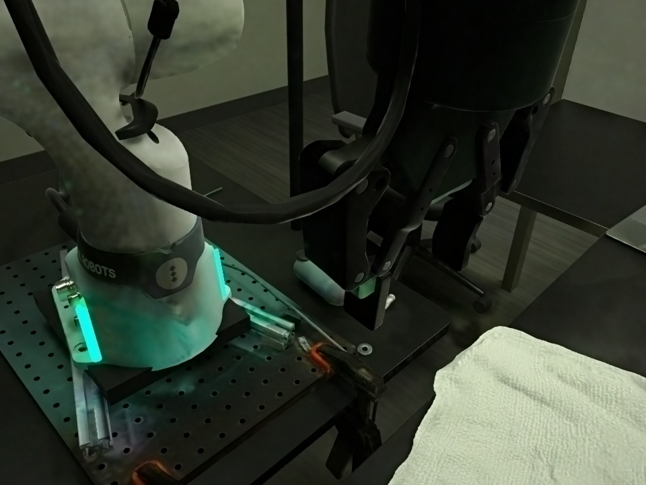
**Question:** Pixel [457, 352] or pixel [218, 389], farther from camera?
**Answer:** Pixel [457, 352].

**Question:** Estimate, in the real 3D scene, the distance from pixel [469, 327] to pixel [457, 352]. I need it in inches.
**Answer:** 5.2 inches.

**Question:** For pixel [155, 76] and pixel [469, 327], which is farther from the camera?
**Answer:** Pixel [469, 327].

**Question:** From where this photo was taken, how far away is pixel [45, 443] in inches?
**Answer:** 22.8 inches.

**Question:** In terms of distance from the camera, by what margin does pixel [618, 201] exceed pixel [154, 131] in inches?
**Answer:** 21.3 inches.

